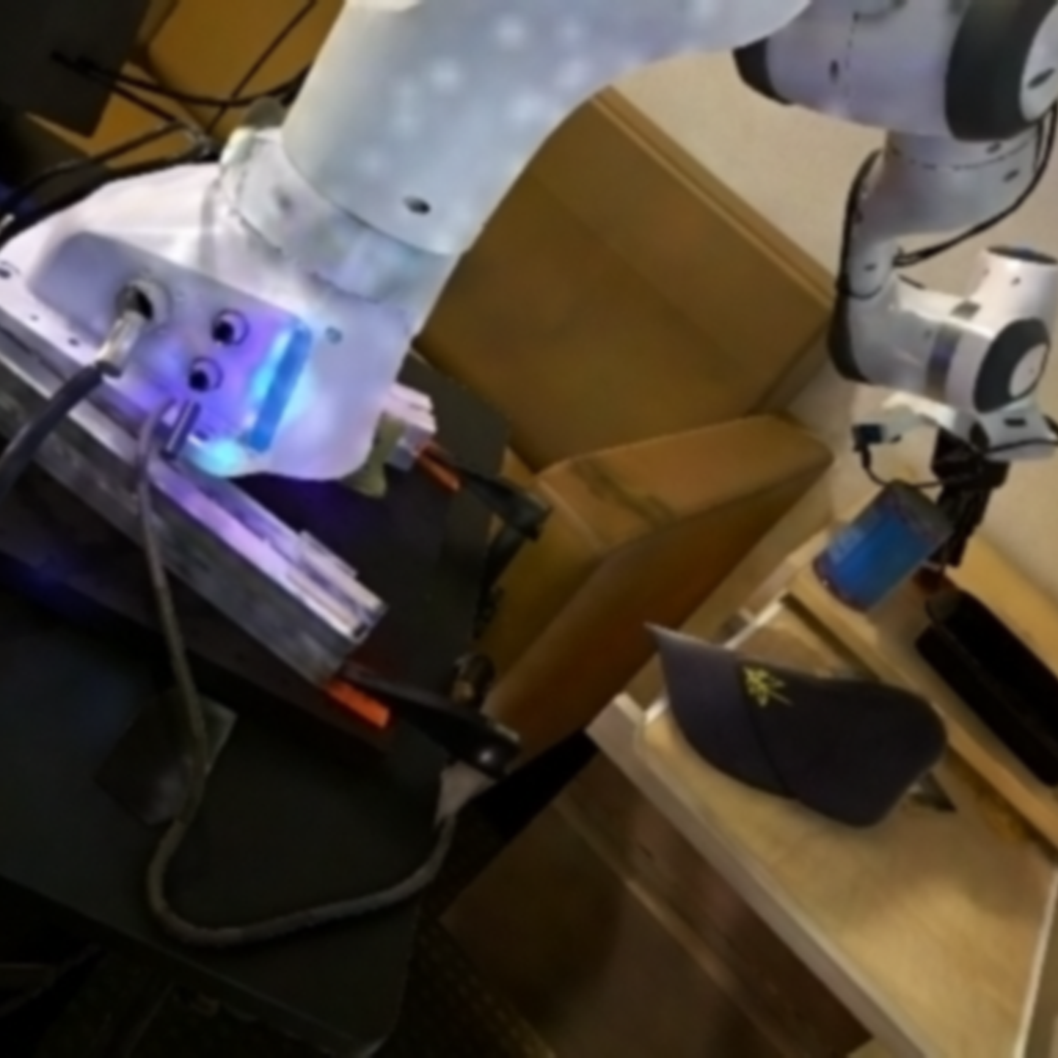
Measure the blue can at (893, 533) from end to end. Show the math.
True size: about 13.2 cm
Opposite edges: (832, 596), (929, 498)
Size in the image = sqrt((929 - 832)^2 + (596 - 498)^2) = 138 px
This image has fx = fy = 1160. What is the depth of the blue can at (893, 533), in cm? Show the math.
Depth = focal length * true size / size in the image = 1160 * 13.2 / 138 = 111.0 cm
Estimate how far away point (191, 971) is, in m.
0.467
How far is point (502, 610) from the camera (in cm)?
109.2
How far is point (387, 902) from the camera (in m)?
0.532
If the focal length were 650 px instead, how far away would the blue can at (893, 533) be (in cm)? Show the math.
Depth = focal length * true size / size in the image = 650 * 13.2 / 138 = 62.2 cm
